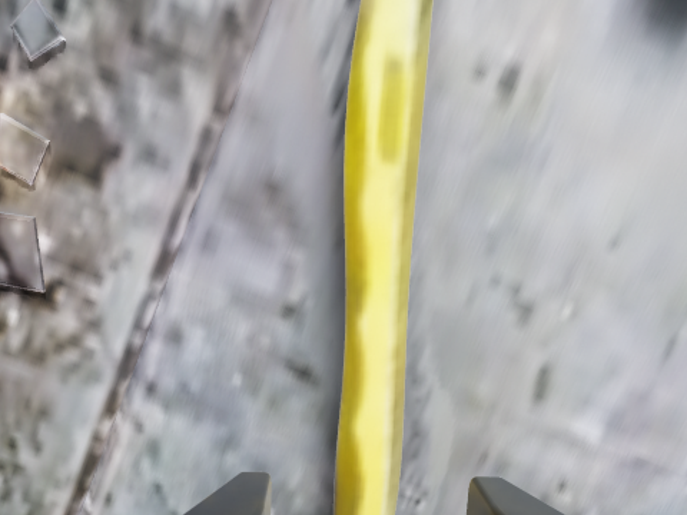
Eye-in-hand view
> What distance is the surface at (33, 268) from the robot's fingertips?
7.6 centimeters
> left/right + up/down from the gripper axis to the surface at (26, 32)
left by 5.4 centimeters / up by 6.5 centimeters
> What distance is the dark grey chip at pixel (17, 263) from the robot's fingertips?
7.8 centimeters
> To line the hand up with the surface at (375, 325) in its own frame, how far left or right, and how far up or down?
right by 0.3 centimeters / up by 1.7 centimeters
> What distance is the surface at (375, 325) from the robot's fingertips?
3.6 centimeters
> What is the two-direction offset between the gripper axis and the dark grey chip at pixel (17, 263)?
left by 6.0 centimeters / up by 2.6 centimeters
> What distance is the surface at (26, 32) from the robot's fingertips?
9.4 centimeters
